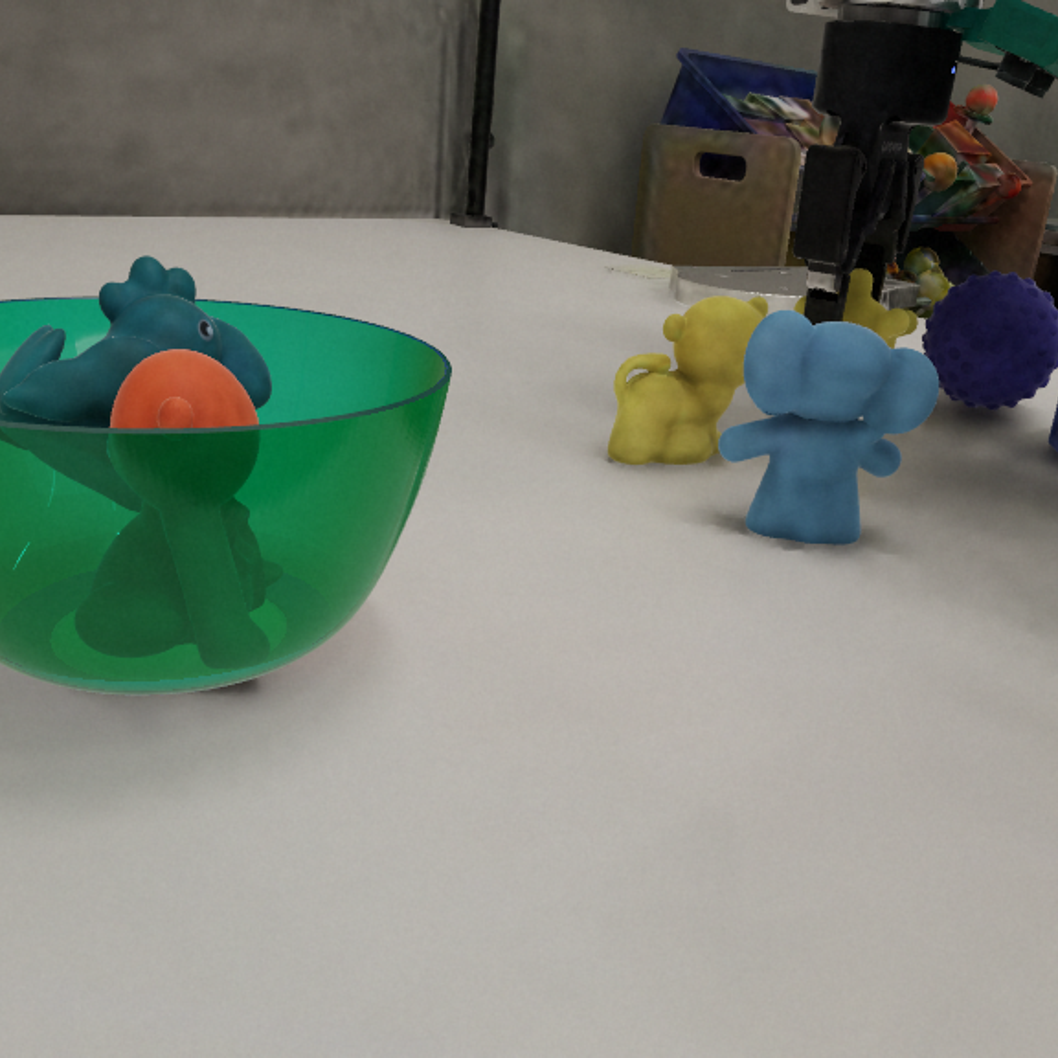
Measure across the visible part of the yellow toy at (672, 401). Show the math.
True size ~ 8.1 cm
Edge pixels: (653, 462), (706, 297)
Size in the image = sqrt((706 - 653)**2 + (462 - 297)**2) = 173 px
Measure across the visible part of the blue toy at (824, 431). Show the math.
True size ~ 8.7 cm
Edge pixels: (792, 539), (856, 325)
Size in the image = sqrt((856 - 792)**2 + (539 - 325)**2) = 223 px
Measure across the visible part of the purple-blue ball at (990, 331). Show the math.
True size ~ 8.0 cm
Edge pixels: (965, 281), (1024, 398)
Size in the image = sqrt((1024 - 965)**2 + (398 - 281)**2) = 131 px
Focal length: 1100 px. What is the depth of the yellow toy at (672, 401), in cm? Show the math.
Depth = focal length * true size / size in the image = 1100 * 8.1 / 173 = 51.5 cm
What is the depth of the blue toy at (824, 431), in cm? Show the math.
Depth = focal length * true size / size in the image = 1100 * 8.7 / 223 = 42.9 cm
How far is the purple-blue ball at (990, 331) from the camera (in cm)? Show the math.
Depth = focal length * true size / size in the image = 1100 * 8.0 / 131 = 67.2 cm
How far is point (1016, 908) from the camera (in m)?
0.239
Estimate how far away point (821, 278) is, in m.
0.608
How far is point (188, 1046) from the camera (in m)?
0.185
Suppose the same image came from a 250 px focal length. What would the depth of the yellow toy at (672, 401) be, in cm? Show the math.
Depth = focal length * true size / size in the image = 250 * 8.1 / 173 = 11.7 cm
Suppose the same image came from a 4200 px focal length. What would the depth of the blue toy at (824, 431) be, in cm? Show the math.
Depth = focal length * true size / size in the image = 4200 * 8.7 / 223 = 163.9 cm
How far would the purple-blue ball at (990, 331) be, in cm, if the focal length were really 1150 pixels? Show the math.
Depth = focal length * true size / size in the image = 1150 * 8.0 / 131 = 70.2 cm
